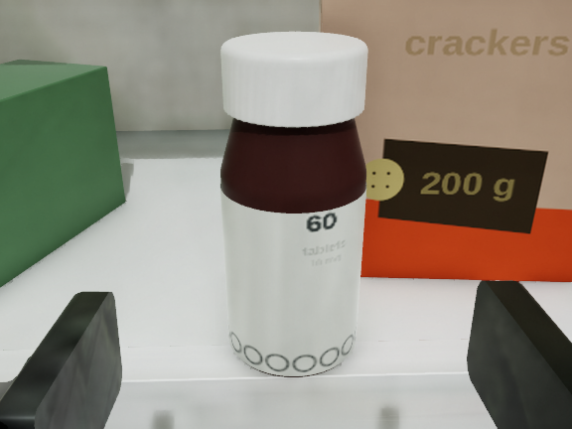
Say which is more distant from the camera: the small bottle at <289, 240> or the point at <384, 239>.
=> point at <384, 239>
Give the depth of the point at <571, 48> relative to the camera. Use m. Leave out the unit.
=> 0.210
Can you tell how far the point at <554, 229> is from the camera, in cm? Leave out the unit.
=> 24.3
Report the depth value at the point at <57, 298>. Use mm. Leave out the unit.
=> 244
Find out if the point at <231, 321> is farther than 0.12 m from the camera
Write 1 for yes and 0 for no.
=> 1
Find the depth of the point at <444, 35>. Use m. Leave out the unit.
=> 0.210
